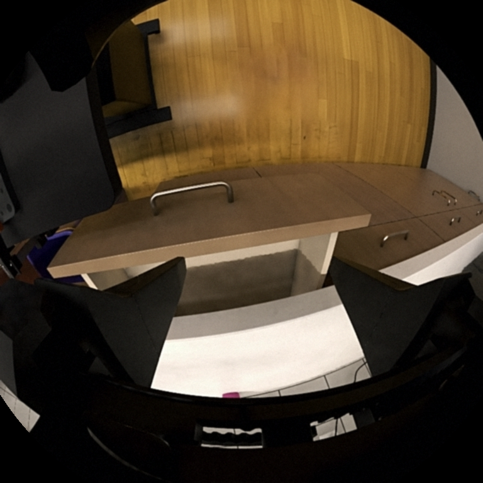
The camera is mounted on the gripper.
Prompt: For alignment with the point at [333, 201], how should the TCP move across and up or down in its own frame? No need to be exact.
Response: 11 cm right; 1 cm up

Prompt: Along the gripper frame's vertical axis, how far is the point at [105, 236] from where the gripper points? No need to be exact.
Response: 2 cm down

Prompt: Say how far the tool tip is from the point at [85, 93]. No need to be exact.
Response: 21 cm

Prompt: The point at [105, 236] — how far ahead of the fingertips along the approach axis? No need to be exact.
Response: 10 cm

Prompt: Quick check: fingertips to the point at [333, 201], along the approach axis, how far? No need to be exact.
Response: 14 cm

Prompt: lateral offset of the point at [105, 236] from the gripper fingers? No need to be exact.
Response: 19 cm left

